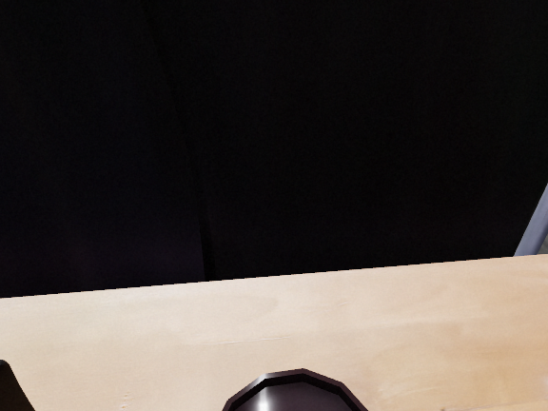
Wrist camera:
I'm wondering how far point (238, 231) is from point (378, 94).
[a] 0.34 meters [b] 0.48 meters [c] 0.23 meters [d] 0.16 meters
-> [a]
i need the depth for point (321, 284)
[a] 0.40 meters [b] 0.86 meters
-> [a]
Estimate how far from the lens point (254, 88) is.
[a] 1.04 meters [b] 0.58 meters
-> [b]
